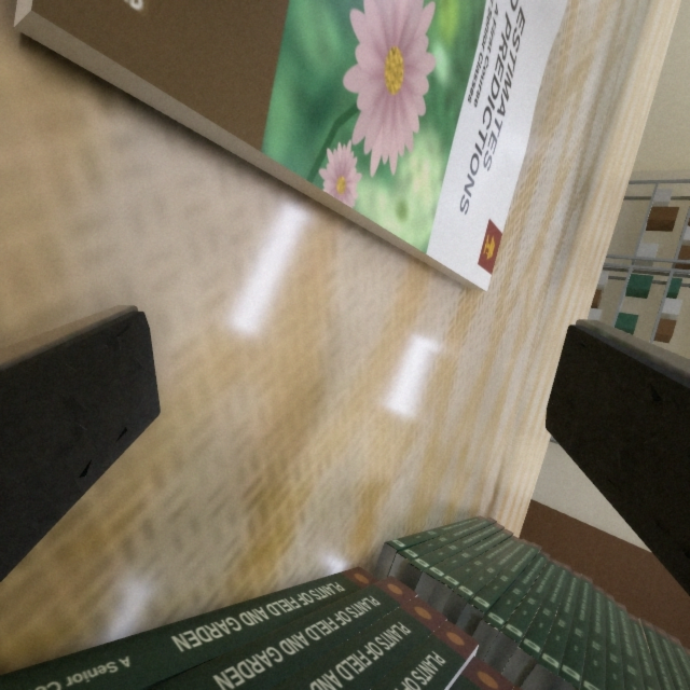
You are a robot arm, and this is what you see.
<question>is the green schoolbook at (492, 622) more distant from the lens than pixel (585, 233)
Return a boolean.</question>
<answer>false</answer>
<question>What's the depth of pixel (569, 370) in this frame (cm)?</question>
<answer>7.4</answer>
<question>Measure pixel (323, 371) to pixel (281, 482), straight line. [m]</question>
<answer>0.053</answer>
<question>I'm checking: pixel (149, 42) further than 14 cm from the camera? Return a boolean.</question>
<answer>false</answer>
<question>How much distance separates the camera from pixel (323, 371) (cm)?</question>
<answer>17.4</answer>
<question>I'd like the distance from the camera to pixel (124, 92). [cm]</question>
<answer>9.1</answer>
